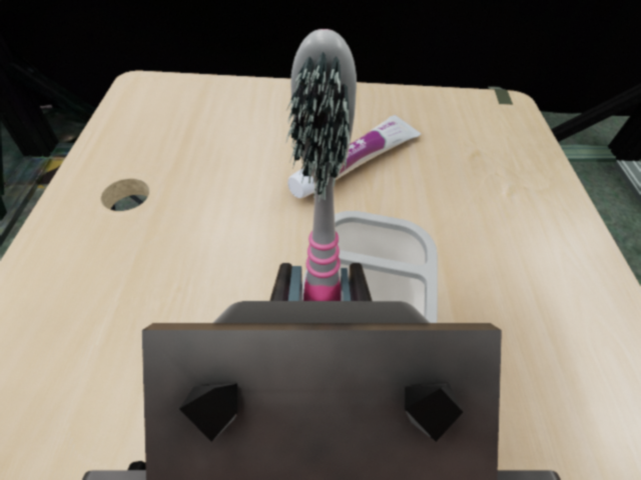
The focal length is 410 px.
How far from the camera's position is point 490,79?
1.558 m

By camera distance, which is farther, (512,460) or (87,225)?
(87,225)

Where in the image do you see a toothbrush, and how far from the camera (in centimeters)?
(327,74), 7.8 centimeters

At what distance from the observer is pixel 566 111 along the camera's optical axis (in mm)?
1648

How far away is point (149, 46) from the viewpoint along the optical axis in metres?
1.420

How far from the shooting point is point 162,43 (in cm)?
142.0

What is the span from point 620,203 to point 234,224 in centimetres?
141.5

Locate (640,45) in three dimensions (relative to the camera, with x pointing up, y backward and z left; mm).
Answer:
(714, -1484, -1172)

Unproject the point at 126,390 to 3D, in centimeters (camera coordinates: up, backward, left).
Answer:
(-11.3, -30.3, 14.5)

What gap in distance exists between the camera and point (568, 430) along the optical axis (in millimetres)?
302

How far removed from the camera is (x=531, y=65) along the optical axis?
152.5 centimetres

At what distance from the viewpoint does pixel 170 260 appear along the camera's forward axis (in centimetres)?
37.9

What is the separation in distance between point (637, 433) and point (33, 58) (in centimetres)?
174.5

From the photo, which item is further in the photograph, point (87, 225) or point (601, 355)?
point (87, 225)

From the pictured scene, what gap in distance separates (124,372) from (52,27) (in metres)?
1.513

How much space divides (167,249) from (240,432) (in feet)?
1.256

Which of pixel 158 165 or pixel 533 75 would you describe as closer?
pixel 158 165

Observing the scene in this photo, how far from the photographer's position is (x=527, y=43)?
147.7 centimetres
